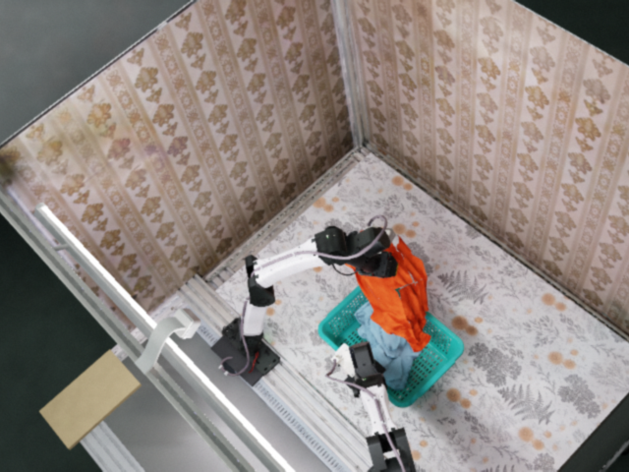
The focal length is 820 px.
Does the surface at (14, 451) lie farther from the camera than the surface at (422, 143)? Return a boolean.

true

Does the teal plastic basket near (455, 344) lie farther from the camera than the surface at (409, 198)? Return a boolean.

false

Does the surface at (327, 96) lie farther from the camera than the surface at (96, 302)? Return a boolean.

true

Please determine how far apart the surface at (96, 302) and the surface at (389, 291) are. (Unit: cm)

92 cm

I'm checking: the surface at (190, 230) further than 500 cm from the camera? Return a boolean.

false

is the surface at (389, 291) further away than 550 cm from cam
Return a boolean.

false

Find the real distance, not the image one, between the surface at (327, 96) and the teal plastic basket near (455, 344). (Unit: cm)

85 cm

